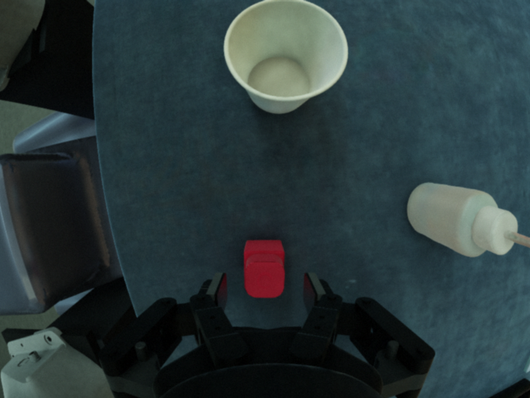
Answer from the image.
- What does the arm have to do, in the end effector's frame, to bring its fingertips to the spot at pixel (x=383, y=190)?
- 112mm to the right, 64mm up, 68mm forward.
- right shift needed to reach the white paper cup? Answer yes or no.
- Yes.
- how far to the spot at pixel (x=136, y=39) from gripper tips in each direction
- 125mm to the left, 218mm up, 66mm forward.
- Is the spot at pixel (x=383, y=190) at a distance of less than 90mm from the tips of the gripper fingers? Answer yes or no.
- No.
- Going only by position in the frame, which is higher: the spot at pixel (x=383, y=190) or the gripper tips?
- The spot at pixel (x=383, y=190).
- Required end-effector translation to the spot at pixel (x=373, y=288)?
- 111mm to the right, 35mm down, 68mm forward.
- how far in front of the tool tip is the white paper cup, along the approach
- Roughly 39mm.
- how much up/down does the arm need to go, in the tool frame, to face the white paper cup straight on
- 177mm up.
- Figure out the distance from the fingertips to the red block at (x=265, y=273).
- Roughly 12mm.
